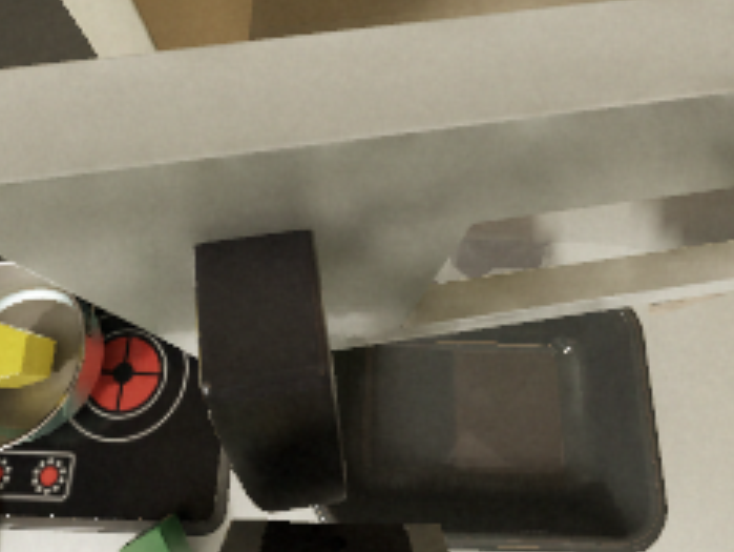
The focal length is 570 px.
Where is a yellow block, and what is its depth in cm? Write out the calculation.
Pixel: (23, 364)
Edge pixels: (3, 387), (15, 328)
Size in pixels = √((15 - 3)² + (387 - 328)²) = 60 px
Real size ≈ 3.8 cm
Distance from the camera = focal length × real size / size in pixels = 570 × 3.8 / 60 = 36.1 cm
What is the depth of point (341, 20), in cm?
19.4
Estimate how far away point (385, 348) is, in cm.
47.6
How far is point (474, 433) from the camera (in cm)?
45.5
